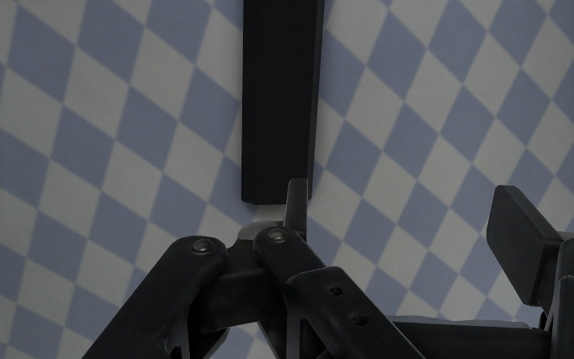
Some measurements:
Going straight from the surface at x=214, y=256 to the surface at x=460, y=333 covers 2 inches.
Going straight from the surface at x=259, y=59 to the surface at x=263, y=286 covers 7 inches.
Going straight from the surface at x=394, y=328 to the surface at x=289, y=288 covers 1 inch.
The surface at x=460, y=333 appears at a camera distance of 4 inches.
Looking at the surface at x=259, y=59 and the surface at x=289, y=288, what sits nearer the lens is the surface at x=289, y=288.
